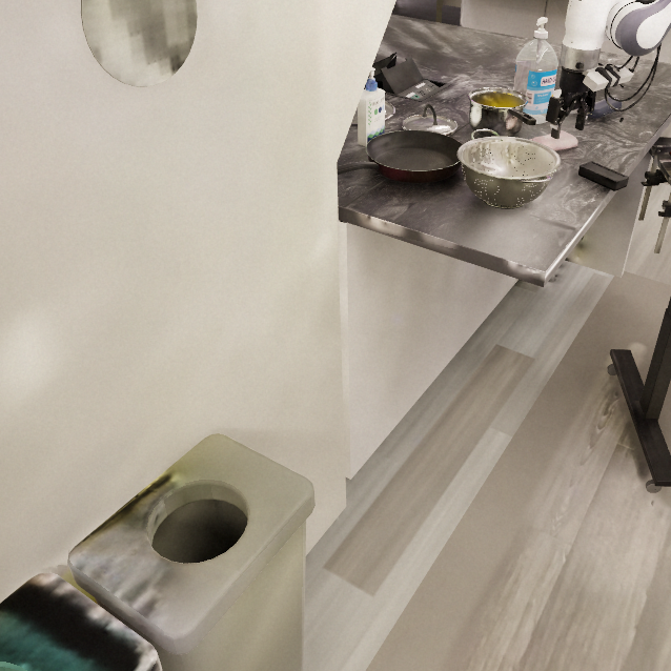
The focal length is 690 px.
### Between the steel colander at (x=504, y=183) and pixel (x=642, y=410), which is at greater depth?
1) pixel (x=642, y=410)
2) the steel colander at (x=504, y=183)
1)

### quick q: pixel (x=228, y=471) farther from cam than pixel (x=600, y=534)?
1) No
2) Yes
1)

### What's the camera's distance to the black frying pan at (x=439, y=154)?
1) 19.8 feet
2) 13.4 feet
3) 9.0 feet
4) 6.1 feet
4)

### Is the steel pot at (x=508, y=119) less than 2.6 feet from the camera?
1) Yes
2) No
2)

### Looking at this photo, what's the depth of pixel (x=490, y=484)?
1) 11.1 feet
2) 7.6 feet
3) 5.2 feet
2)

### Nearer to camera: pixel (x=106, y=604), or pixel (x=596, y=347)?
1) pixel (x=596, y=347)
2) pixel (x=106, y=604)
2)

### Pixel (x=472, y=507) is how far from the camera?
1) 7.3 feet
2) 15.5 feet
1)

